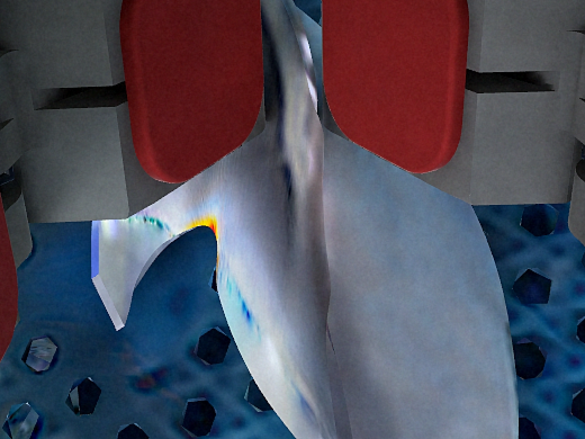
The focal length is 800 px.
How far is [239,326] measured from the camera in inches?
5.22

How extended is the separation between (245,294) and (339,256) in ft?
0.056

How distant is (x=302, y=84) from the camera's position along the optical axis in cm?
13.4

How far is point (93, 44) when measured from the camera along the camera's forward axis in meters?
0.097

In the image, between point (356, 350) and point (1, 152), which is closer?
point (1, 152)

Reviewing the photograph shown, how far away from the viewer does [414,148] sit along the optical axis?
11.1 centimetres

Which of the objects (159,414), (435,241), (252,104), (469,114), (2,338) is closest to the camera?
(2,338)

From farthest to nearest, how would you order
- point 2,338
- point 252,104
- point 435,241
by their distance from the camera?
point 435,241
point 252,104
point 2,338

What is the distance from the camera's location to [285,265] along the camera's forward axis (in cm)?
12.5

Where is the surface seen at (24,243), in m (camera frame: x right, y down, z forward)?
(-0.034, 0.003, 0.101)

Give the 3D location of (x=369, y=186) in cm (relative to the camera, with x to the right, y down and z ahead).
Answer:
(1.4, -0.6, 14.4)

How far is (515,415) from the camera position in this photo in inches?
5.62

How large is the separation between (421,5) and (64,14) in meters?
0.044

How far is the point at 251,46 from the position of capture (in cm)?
12.2

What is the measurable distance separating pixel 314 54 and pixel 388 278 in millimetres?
44

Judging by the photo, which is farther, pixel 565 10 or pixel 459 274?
pixel 459 274

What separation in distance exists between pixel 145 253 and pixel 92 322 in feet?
0.072

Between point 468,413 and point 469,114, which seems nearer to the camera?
point 469,114

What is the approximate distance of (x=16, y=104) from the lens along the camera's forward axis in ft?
0.322

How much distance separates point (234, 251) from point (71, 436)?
73 millimetres

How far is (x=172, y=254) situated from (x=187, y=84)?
90mm

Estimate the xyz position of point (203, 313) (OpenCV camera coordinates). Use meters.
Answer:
(-0.021, 0.022, 0.188)

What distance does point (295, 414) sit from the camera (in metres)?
0.112
